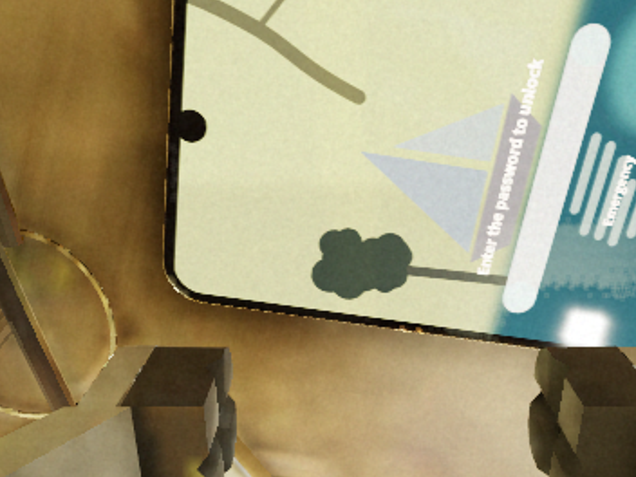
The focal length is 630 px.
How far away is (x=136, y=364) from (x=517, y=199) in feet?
0.264

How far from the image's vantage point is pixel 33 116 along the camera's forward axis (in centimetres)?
13.4

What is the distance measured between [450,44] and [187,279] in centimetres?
7.0

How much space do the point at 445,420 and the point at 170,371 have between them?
9.5 centimetres

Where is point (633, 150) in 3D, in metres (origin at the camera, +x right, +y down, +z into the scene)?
(0.061, -0.017, 0.120)

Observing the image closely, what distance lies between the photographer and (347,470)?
0.520ft

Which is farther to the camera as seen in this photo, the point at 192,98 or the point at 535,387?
the point at 535,387

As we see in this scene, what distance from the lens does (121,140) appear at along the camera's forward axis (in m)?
0.134

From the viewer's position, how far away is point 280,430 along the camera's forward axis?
15.5cm

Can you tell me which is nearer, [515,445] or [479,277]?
[479,277]

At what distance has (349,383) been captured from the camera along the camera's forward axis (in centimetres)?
15.0

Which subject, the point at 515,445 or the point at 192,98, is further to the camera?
the point at 515,445

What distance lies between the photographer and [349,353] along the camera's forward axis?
0.148 m

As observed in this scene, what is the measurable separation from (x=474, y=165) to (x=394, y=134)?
0.017 meters

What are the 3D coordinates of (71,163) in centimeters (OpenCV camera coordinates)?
(-5.2, -1.6, 13.6)

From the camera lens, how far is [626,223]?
12.4 cm

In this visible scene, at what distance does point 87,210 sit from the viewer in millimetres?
139

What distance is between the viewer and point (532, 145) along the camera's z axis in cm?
12.0

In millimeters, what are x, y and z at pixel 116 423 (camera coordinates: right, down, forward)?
(-22, 20, 68)

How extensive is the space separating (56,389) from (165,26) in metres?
0.086

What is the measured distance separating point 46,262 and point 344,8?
0.281 ft
